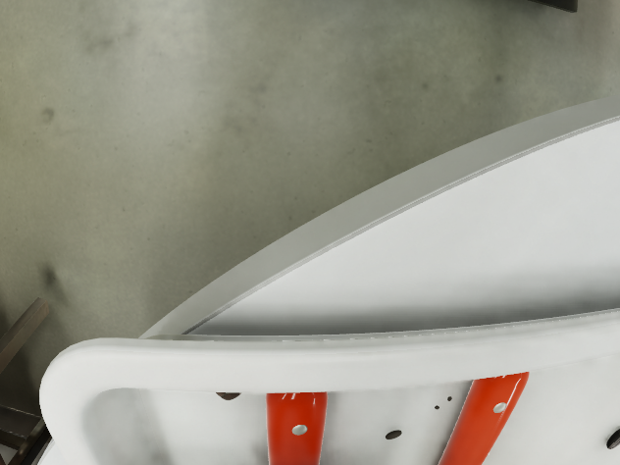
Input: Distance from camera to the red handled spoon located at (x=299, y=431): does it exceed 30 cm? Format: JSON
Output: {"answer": false}
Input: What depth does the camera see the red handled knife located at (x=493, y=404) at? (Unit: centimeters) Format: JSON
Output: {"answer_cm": 11.5}
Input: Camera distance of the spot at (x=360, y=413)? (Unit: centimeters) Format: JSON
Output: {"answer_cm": 12.8}
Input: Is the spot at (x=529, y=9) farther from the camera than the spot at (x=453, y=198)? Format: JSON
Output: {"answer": true}
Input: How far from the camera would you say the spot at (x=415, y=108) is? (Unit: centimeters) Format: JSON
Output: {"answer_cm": 79.4}
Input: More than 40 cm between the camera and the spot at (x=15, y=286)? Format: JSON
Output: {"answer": true}
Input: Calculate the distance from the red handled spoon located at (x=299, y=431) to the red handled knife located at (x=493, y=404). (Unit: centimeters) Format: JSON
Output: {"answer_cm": 5.9}
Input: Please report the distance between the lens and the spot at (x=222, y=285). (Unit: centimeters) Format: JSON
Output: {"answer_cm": 13.3}
